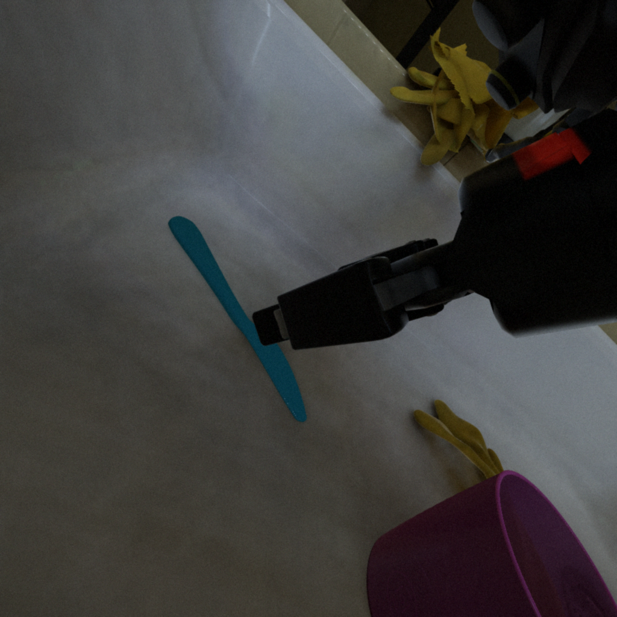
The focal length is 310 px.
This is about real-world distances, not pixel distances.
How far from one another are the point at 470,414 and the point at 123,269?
0.385 metres

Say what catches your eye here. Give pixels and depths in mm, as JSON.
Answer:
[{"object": "blue plastic knife", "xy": [183, 234], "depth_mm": 222}, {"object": "crumpled yellow glove", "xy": [460, 116], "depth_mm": 261}]

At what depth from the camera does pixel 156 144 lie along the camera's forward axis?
8.73 inches

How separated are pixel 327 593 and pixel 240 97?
1.153 feet

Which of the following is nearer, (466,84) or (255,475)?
(255,475)

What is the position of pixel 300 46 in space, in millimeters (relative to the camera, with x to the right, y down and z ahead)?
(-7, -223, 260)

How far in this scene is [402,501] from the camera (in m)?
0.206

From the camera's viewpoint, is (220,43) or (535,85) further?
(220,43)

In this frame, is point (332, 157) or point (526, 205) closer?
point (526, 205)

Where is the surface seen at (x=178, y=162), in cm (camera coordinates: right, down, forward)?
(-11.1, -12.4, 26.0)

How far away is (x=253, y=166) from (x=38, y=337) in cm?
23.8

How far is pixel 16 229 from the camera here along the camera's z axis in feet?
0.468

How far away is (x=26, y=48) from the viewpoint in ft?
0.387

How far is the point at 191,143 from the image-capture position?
0.264 m

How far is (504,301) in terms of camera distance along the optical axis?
0.110m

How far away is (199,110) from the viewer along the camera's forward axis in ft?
0.833

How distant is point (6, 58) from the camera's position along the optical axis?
113 millimetres

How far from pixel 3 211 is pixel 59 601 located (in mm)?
152
